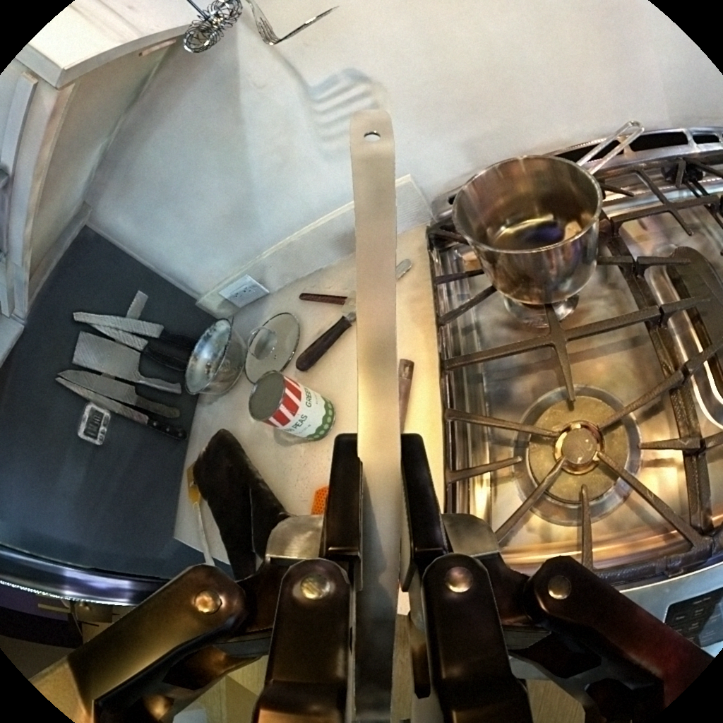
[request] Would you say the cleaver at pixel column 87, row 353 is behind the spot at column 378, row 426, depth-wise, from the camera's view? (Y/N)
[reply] Y
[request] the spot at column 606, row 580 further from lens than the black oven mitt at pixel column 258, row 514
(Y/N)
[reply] N
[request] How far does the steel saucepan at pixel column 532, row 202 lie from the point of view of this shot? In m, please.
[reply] The camera is 0.347 meters from the steel saucepan at pixel column 532, row 202.
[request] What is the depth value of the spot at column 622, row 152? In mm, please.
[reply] I'd say 304 millimeters.
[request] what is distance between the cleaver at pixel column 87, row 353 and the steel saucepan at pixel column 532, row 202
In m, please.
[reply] About 0.881 meters apart.
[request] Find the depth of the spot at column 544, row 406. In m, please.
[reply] I'd say 0.339 meters.
